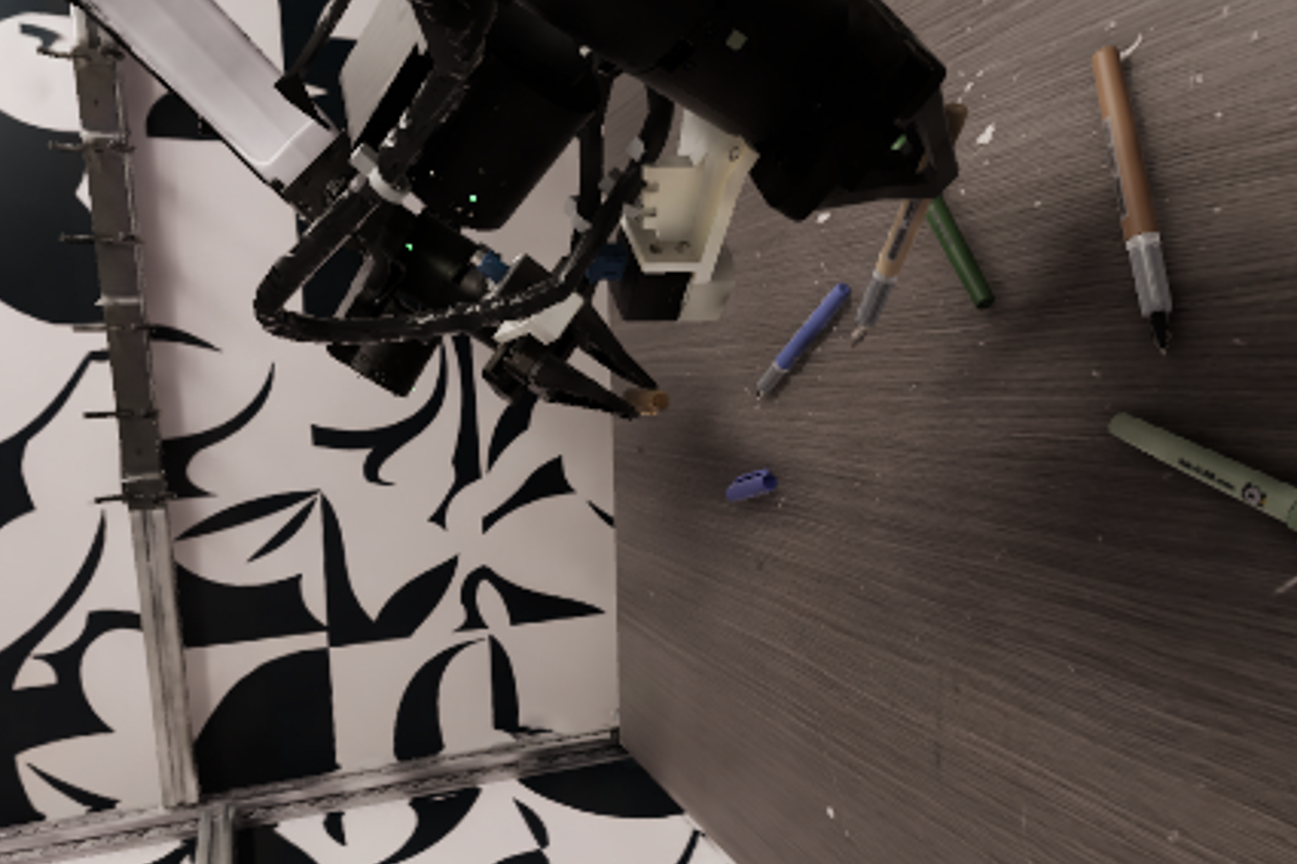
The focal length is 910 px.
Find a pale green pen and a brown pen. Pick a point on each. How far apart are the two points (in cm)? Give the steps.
Pale green pen: pixel (1191, 459), depth ≈ 34.1 cm
Brown pen: pixel (1142, 254), depth ≈ 35.3 cm
Offset in the image plane ≈ 8.1 cm
Depth offset = 35.3 - 34.1 = 1.2 cm
Distance = sqrt(offset in the image plane^2 + depth offset^2) = sqrt(8.1^2 + 1.2^2) = 8.2 cm
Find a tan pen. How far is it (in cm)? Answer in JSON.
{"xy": [895, 245], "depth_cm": 41.1}
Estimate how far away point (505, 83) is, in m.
0.283
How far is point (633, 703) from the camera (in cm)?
94.3
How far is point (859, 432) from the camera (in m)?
0.548
